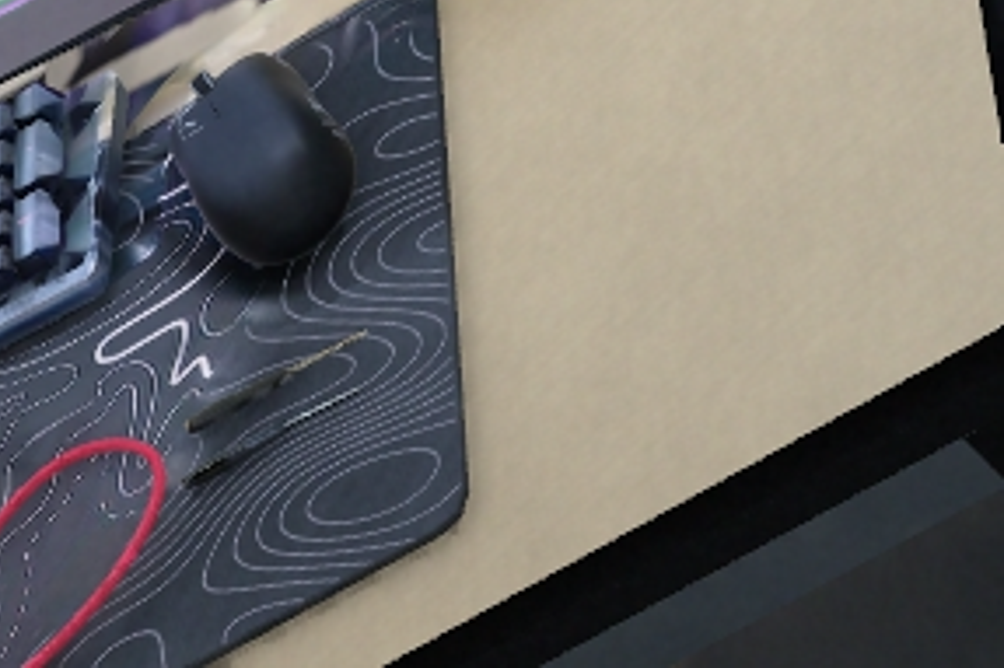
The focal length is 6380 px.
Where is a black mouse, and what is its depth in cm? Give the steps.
Location: (257, 194)
Edge pixels: (195, 209), (322, 108)
Size in the image = √((322 - 195)² + (209 - 108)²) = 162 px
Real size ≈ 6.1 cm
Depth = focal length · real size / size in the image = 6380 · 6.1 / 162 = 240.2 cm
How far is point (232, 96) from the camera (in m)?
2.404
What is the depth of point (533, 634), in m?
2.195
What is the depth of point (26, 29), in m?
2.520
